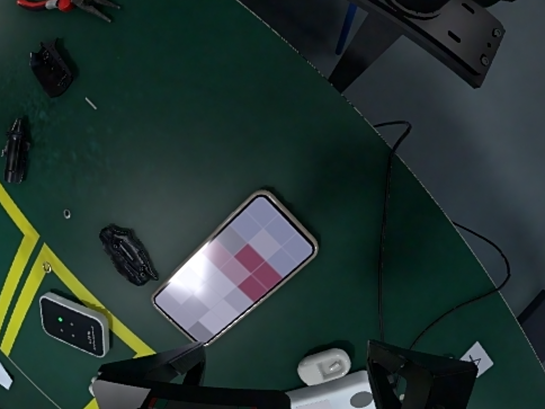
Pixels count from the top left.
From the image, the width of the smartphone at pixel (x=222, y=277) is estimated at 0.080 m.
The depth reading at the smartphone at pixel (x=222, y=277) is 0.294 m.
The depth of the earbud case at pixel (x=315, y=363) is 0.304 m.
